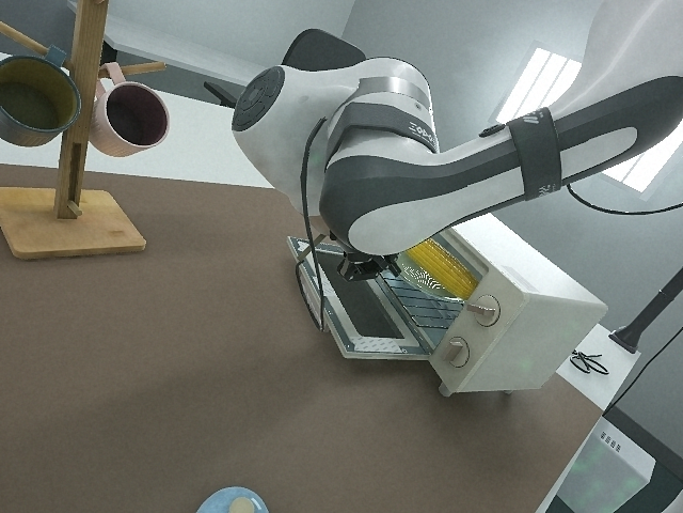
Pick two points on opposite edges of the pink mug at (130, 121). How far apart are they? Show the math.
True size ≈ 10.2 cm
Opposite edges: (125, 157), (136, 82)
Size in pixels = √((136 - 125)² + (157 - 82)²) = 76 px
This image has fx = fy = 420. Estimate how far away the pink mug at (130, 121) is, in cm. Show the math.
Distance = focal length · true size / size in pixels = 420 · 10.2 / 76 = 56.4 cm
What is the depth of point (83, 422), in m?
0.372
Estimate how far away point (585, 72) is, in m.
0.275
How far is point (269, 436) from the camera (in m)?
0.437
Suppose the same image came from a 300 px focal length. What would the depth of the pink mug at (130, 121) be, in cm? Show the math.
Distance = focal length · true size / size in pixels = 300 · 10.2 / 76 = 40.3 cm
